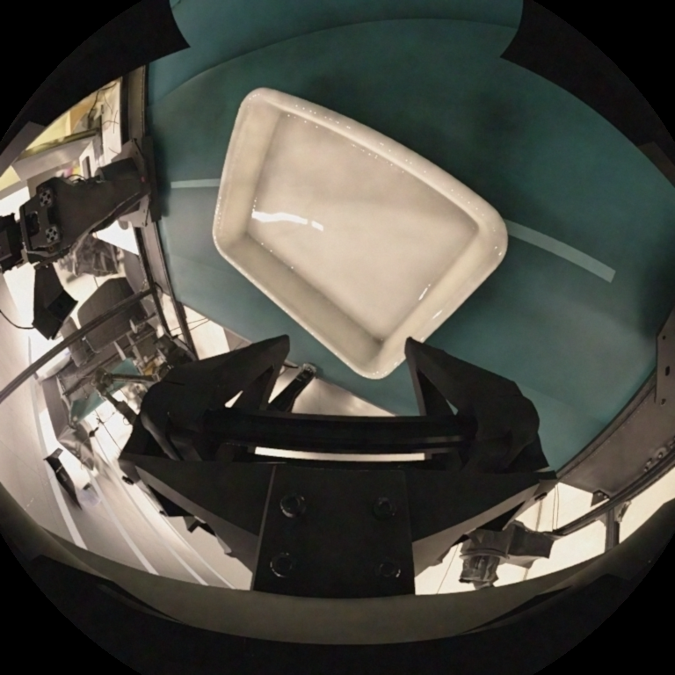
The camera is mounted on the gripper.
**Question:** Point (331, 276): how far in front of the fingers, along the direction the hand points?
**Answer:** Approximately 0.162 m.

**Question:** would 0.3 m of forward travel leave the gripper short of the white tray at (366, 252)
True or false?
**Answer:** False.

**Question:** Suppose you drive the end effector forward by 0.1 m. Would you still come up short of point (291, 76)? True or false?
**Answer:** True.

**Question:** Would you say point (514, 115) is less than 0.3 m from the gripper's fingertips? True or false?
**Answer:** True.

